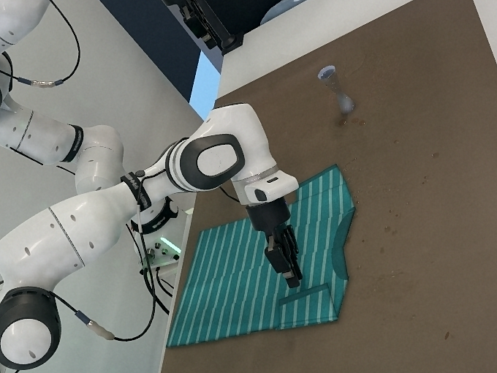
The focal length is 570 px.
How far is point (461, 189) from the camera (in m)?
1.055
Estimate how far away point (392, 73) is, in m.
1.378
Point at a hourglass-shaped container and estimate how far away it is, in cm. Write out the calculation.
Pixel: (344, 102)
Opposite edges: (323, 68), (349, 112)
Size in pixels = sqrt((349 - 323)^2 + (112 - 68)^2) = 51 px
Real size: about 12.4 cm
Distance = focal length * real size / size in pixels = 570 * 12.4 / 51 = 138.6 cm
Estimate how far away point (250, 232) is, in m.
1.316
